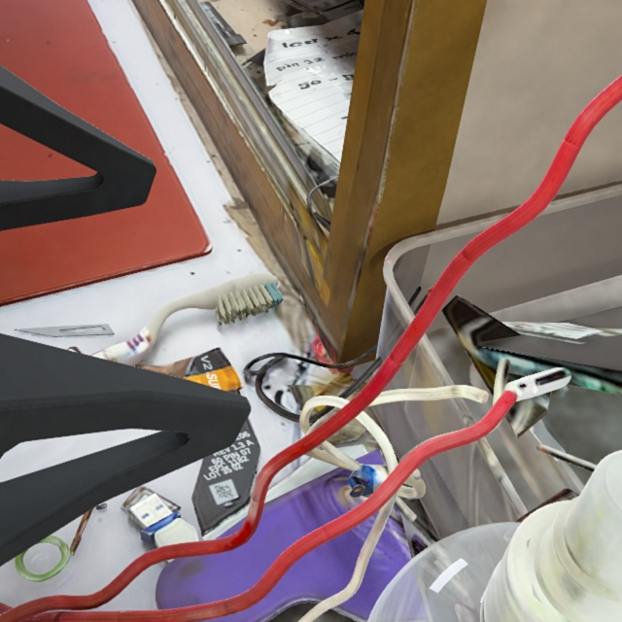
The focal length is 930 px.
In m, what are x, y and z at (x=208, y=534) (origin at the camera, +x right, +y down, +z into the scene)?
(-0.037, 0.081, 0.340)

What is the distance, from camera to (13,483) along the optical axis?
19.9 centimetres

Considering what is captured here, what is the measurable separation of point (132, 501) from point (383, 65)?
0.181 meters

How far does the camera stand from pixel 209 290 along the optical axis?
404mm

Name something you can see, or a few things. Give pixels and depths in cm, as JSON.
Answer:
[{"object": "small white usb connector", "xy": [146, 515], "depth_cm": 33.8}, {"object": "red cable", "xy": [248, 601], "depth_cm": 25.5}]

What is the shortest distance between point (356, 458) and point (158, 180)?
0.612 ft

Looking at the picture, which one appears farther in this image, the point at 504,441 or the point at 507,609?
the point at 504,441

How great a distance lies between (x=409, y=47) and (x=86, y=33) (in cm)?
33.3

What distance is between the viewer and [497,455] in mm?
318

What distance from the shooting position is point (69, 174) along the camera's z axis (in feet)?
1.534

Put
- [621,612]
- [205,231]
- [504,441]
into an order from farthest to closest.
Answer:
[205,231], [504,441], [621,612]

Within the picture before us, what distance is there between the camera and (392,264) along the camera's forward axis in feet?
1.085

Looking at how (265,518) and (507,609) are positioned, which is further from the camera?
(265,518)

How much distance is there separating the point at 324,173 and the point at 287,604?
210mm

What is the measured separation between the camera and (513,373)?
0.303m

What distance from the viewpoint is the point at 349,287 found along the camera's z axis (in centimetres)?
36.0

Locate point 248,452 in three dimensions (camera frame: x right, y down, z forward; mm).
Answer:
(-25, 55, 364)

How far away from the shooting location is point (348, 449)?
1.209 feet
